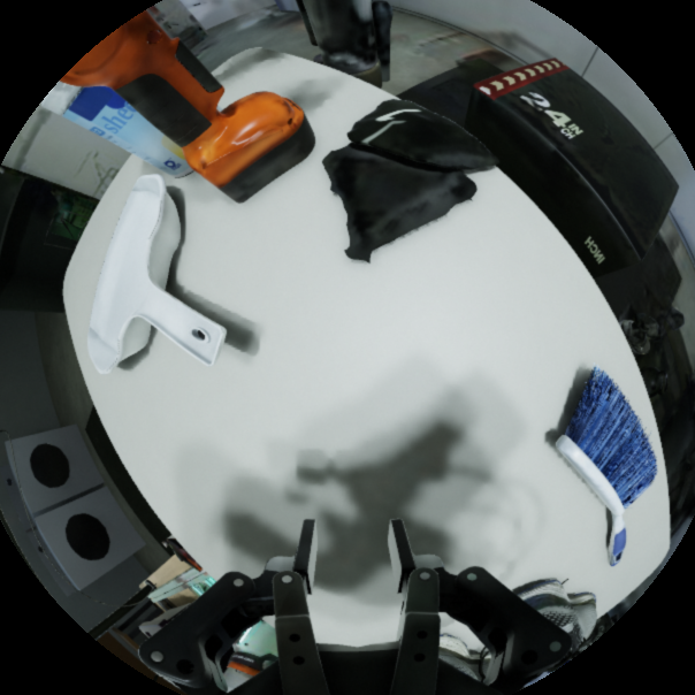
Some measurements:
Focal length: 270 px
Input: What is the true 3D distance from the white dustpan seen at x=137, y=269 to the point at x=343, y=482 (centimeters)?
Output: Best guess: 34.0 centimetres.
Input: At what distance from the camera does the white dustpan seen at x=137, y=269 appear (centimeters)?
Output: The depth is 25.5 centimetres.
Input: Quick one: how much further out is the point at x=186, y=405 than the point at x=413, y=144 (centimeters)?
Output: Just about 8.2 centimetres.
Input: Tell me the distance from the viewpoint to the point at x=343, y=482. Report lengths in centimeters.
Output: Maybe 21.5 centimetres.
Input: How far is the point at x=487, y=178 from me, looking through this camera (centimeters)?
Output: About 17.9 centimetres.
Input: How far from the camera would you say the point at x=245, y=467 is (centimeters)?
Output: 23.4 centimetres, roughly.
